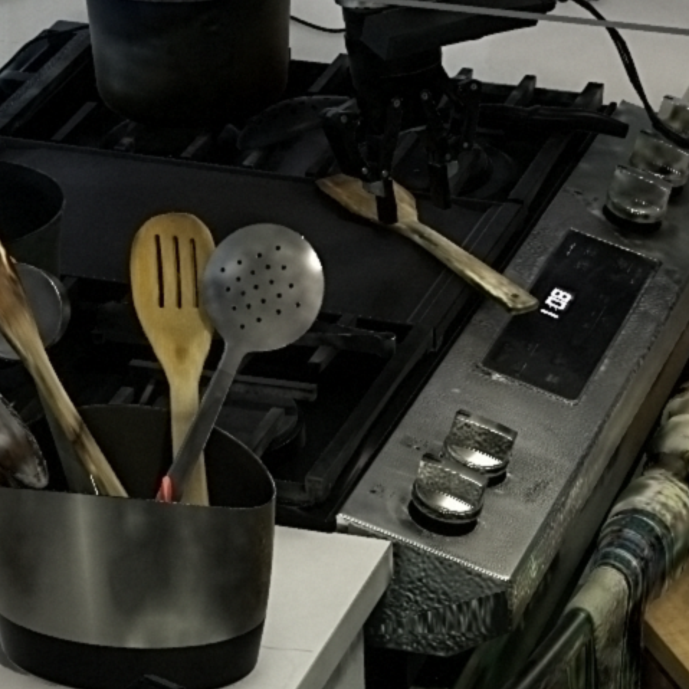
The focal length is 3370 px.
the light wooden spatula at (x=501, y=289) z-depth = 265 centimetres
pixel (x=488, y=294) distance to camera = 265 centimetres
camera-to-pixel (x=688, y=633) distance = 262 centimetres
